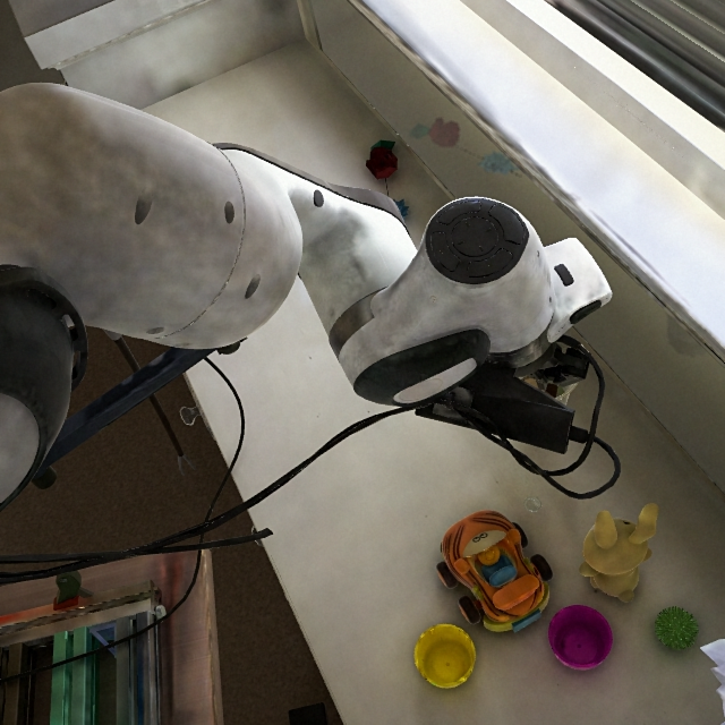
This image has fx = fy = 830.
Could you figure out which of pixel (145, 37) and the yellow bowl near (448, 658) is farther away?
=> Pixel (145, 37)
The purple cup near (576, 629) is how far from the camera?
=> 821 millimeters
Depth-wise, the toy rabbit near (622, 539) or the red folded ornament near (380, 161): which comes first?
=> The toy rabbit
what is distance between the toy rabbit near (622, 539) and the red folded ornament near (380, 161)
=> 727 millimeters
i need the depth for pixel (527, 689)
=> 798 millimeters
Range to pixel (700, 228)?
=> 728 millimeters
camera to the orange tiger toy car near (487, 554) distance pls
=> 829 millimeters
